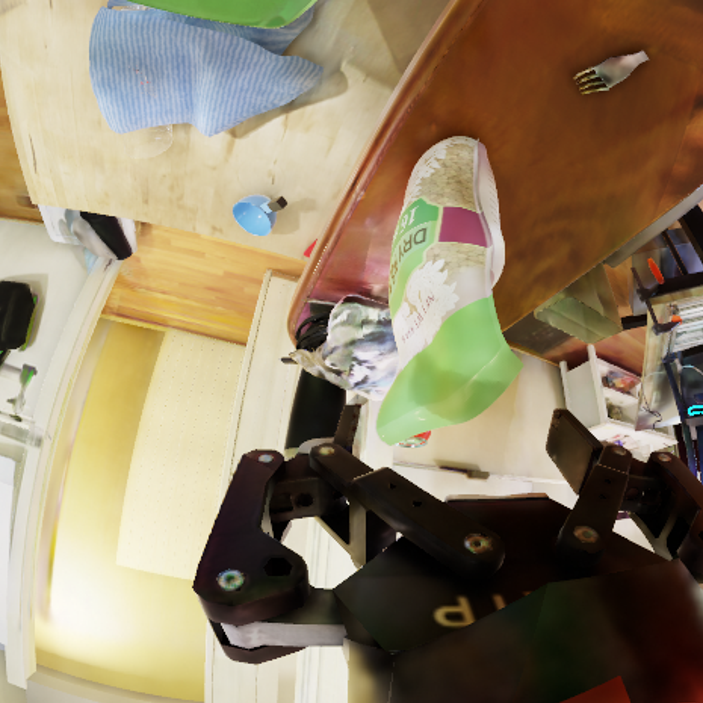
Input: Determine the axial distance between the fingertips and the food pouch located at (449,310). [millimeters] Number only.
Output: 15
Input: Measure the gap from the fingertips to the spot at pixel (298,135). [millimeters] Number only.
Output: 408
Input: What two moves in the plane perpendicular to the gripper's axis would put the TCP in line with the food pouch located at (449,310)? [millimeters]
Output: 3 left, 46 up
